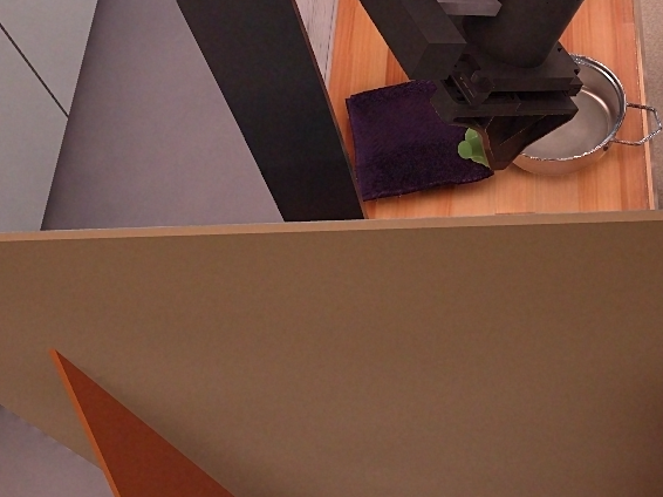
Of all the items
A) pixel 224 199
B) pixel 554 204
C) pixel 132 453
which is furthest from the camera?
pixel 224 199

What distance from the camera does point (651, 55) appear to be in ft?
4.631

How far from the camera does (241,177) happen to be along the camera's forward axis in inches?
57.62

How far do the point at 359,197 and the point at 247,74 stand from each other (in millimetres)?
154

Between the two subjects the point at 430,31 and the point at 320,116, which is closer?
the point at 430,31

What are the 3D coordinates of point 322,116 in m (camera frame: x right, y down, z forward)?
(-0.006, -0.085, 0.647)

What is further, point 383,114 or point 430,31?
point 383,114

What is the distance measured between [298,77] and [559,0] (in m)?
0.158

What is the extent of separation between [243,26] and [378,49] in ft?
0.974

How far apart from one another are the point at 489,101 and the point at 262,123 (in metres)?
0.147

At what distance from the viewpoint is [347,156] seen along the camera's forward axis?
68.9 centimetres

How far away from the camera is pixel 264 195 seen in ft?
4.724

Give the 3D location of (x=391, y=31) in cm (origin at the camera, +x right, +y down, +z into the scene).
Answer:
(3.3, -11.8, 55.0)

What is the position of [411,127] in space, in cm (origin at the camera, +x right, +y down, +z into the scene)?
(6.3, -9.5, 79.3)

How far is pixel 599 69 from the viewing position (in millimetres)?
762

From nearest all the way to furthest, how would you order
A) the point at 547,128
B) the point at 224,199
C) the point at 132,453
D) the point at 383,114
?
the point at 547,128, the point at 383,114, the point at 132,453, the point at 224,199

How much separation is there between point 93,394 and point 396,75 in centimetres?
36.8

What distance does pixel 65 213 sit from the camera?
150.2cm

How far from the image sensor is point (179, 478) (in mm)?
1021

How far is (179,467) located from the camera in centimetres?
102.2

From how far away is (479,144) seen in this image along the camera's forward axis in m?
0.684

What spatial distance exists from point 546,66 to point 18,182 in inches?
37.80

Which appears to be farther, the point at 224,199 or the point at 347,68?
the point at 224,199
